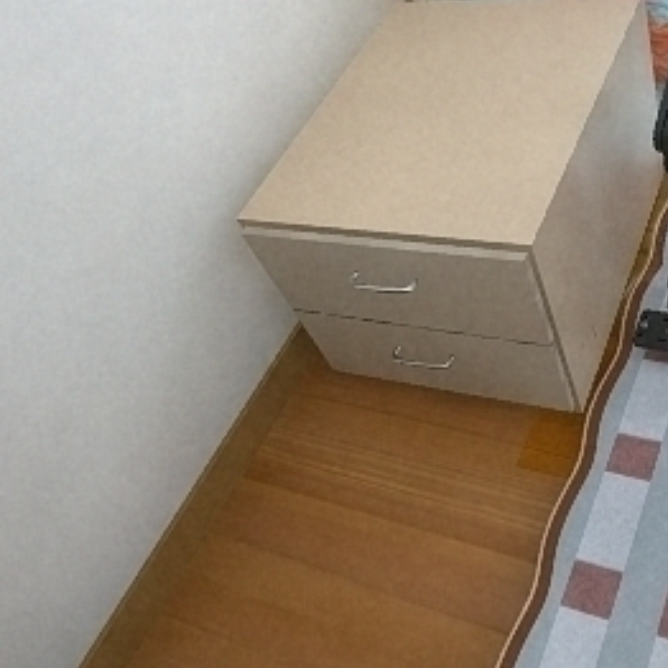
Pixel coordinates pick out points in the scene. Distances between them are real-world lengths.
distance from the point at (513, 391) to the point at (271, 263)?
Roughly 0.41 metres.
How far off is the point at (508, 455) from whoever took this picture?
Roughly 1.21 metres.
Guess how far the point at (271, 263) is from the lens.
Roughly 1.22 metres.
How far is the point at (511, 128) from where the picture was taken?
Roughly 1.08 metres.
